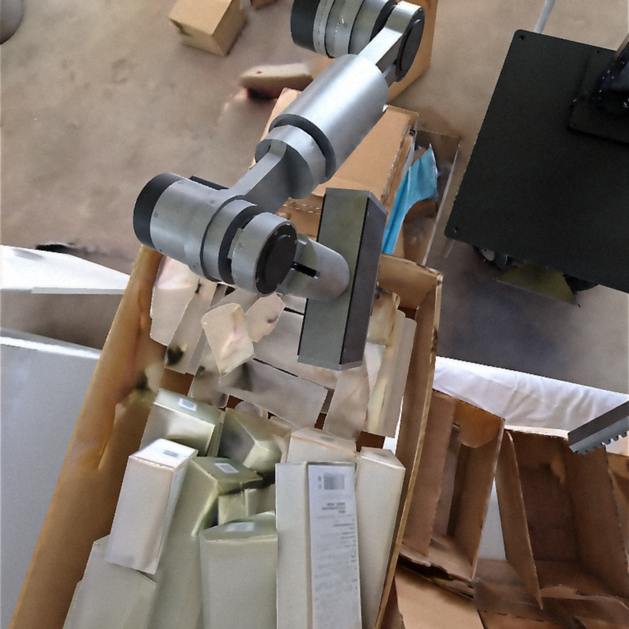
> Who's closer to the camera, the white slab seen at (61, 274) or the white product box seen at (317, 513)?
The white product box.
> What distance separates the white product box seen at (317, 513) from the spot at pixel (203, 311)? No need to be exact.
Roughly 0.32 m.
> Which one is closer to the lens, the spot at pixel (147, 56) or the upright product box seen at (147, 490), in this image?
The upright product box seen at (147, 490).
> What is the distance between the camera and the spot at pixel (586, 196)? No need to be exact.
Roughly 0.99 m.
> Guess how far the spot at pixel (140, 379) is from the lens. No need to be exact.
Roughly 0.61 m.
